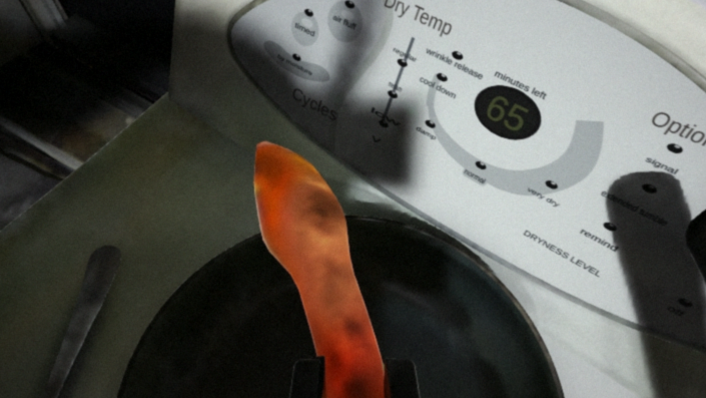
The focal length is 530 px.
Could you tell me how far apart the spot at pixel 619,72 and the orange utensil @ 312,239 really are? Looks like 159 mm.
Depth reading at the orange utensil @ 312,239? I'd say 158 mm.
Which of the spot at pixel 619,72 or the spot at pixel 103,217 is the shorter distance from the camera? The spot at pixel 619,72, I think.
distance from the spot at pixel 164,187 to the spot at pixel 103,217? Around 41 mm, point to point.
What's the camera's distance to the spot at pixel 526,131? The camera is 259 mm from the spot at pixel 526,131.
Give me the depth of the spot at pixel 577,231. The camera is 264 mm from the spot at pixel 577,231.
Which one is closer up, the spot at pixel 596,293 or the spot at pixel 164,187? I'd say the spot at pixel 596,293.
